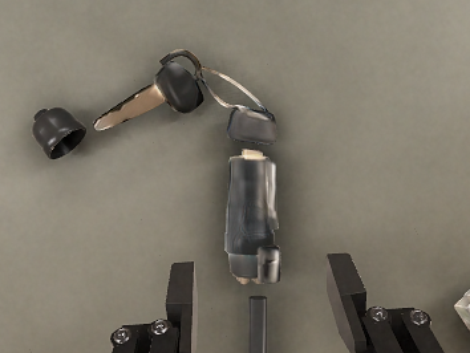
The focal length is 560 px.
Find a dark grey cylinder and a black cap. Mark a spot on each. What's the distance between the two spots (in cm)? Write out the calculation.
Dark grey cylinder: pixel (256, 244), depth ≈ 21.5 cm
Black cap: pixel (59, 137), depth ≈ 22.1 cm
Gap across the image ≈ 8.9 cm
Depth gap = 22.1 - 21.5 = 0.6 cm
Straight-line distance = √(gap across the image² + depth gap²) = √(8.9² + 0.6²) = 8.9 cm
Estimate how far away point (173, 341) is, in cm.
14.7
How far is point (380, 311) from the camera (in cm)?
15.1
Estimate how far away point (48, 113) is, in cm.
22.5
